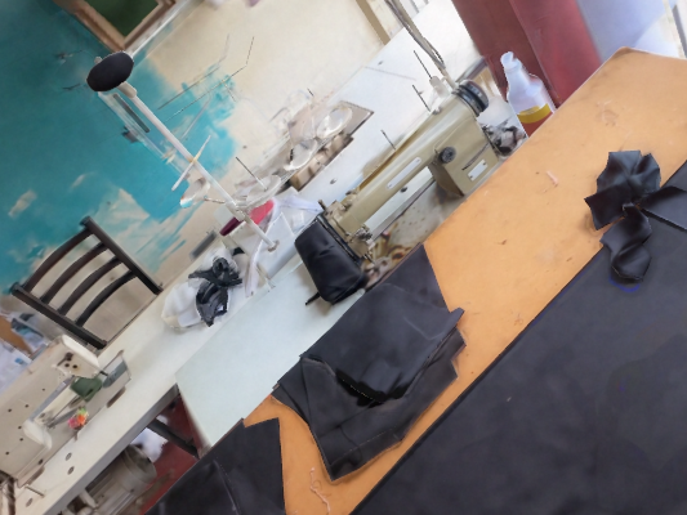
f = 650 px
Which is the closer of the two, the translucent plastic bottle at pixel column 535, row 98 or the crumpled black fabric scrap at pixel column 645, row 178?
The crumpled black fabric scrap

Which is the closer of the two, the surface at column 596, row 104 or the surface at column 179, row 326?
The surface at column 596, row 104

Which is the closer of the two, the surface at column 480, row 425 or the surface at column 590, row 169?
The surface at column 480, row 425

Which is the closer of the two, the surface at column 93, row 412 or the surface at column 667, row 260?
The surface at column 667, row 260

Please report the distance between the lens and the surface at column 13, row 460.
Roughly 1.98 meters

How far is the translucent plastic bottle at pixel column 535, row 98 located from the crumpled black fabric scrap at pixel column 645, row 178?
Roughly 0.45 meters

Estimate the real-world distance between the surface at column 596, row 104 and the surface at column 667, row 260.
Roughly 0.43 meters

So how far is the surface at column 179, row 326 from the surface at column 590, row 169?
Roughly 1.30 meters

